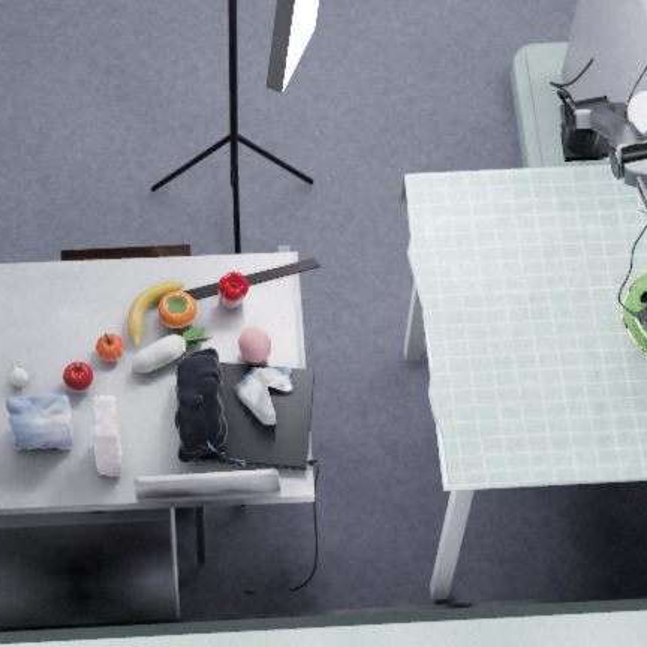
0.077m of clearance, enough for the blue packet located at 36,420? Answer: no
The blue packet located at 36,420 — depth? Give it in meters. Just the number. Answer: 3.98
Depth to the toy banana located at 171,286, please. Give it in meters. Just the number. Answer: 4.23
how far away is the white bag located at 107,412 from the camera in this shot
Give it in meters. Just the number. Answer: 3.91
